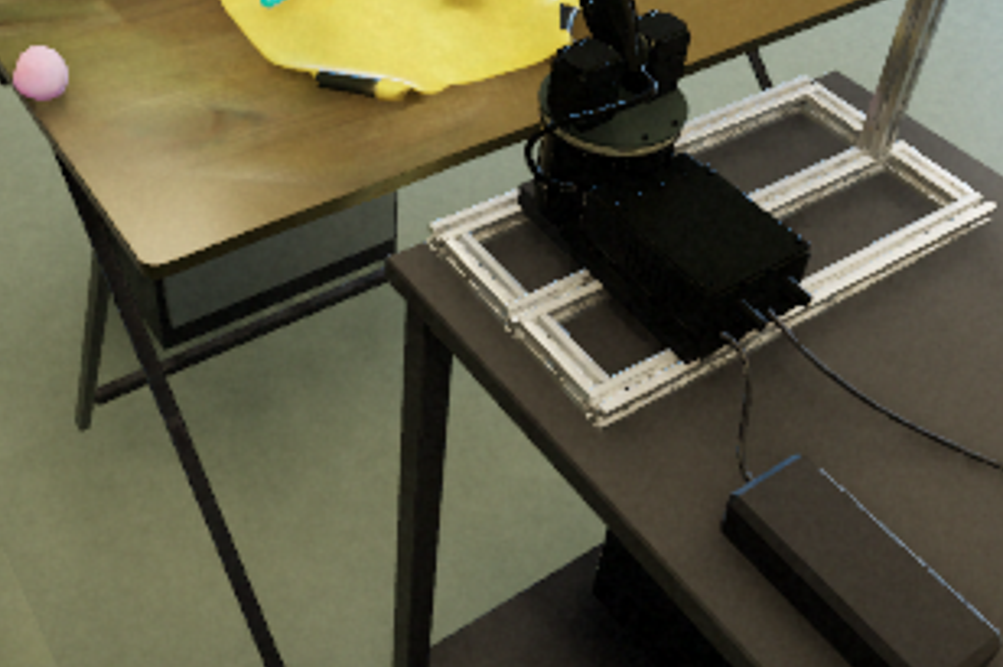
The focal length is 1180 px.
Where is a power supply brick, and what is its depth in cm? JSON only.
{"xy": [828, 571], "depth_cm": 61.0}
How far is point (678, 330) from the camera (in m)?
0.719
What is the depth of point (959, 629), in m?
0.588
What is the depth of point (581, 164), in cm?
76.5
